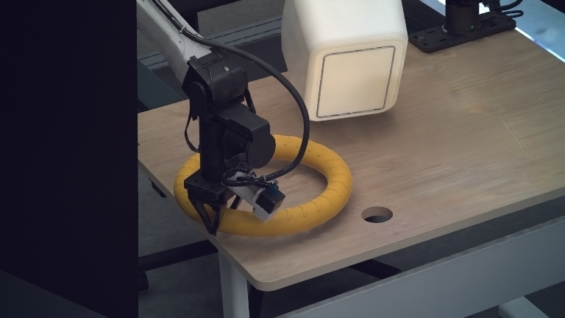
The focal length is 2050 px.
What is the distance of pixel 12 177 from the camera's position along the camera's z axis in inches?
59.76

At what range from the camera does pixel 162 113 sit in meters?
3.569

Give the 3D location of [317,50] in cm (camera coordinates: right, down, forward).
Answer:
(5.6, -17.5, 331.0)

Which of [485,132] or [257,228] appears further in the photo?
[485,132]

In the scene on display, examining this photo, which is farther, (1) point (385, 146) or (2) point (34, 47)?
(1) point (385, 146)

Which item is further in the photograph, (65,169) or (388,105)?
(388,105)

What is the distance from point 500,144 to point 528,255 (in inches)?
9.86

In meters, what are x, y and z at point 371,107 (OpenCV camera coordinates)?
(0.151, -0.088, 3.490)

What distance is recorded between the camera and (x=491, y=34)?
12.372 ft

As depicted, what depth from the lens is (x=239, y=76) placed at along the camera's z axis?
305.8 centimetres

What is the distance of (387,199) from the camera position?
10.778 feet

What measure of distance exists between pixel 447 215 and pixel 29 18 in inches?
73.20

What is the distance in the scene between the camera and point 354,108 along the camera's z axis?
348.4 cm

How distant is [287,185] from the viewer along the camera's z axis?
3339 mm

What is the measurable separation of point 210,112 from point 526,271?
79.7cm

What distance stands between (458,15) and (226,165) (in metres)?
0.789

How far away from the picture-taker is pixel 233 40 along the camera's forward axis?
5.046m
